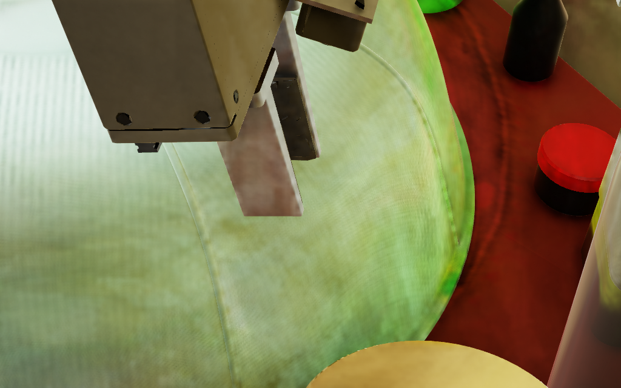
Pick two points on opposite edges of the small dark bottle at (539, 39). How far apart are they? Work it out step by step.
Real span ≈ 3.9 cm
Endpoints: (508, 33), (560, 44)
Span in pixels = sqrt((560 - 508)^2 + (44 - 33)^2) = 53 px
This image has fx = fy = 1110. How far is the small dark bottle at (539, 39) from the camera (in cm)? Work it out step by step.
Depth = focal length * real span / span in pixels = 1110 * 3.9 / 53 = 81.7 cm
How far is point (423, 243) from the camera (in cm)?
64.8
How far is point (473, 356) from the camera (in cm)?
56.9
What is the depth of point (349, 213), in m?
0.582
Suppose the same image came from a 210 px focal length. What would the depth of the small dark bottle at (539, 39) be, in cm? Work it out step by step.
Depth = focal length * real span / span in pixels = 210 * 3.9 / 53 = 15.5 cm
